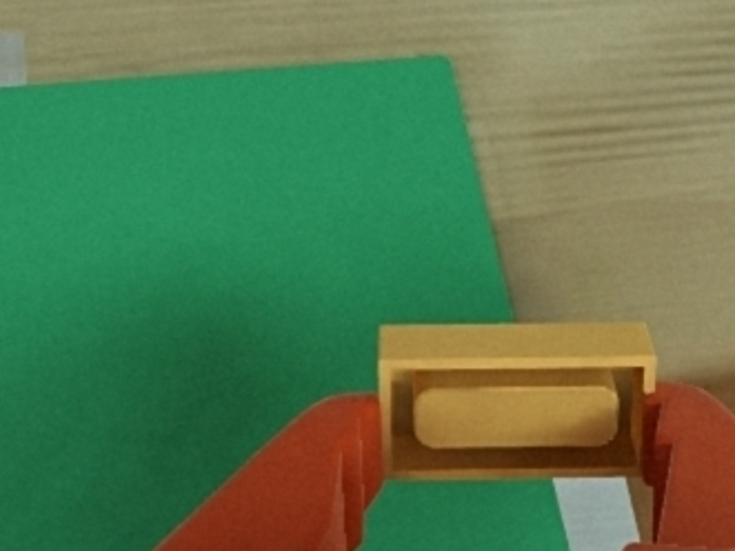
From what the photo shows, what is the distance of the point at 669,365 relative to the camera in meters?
0.334

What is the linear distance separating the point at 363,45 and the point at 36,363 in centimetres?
9.7

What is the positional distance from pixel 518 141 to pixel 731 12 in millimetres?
60

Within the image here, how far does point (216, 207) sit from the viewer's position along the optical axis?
323 millimetres

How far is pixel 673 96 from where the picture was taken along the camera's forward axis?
36.3 cm

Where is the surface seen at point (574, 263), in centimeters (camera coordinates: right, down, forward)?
(3.9, -0.2, 34.1)

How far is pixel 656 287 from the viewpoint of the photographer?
0.342 m

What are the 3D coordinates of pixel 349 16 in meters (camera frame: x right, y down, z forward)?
(-0.003, -0.052, 0.359)

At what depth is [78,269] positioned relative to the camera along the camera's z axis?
31.3 cm

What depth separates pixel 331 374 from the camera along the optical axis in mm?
311

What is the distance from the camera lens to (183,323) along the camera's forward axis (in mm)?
311

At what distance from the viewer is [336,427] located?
19.2 centimetres

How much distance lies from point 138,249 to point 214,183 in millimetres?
19
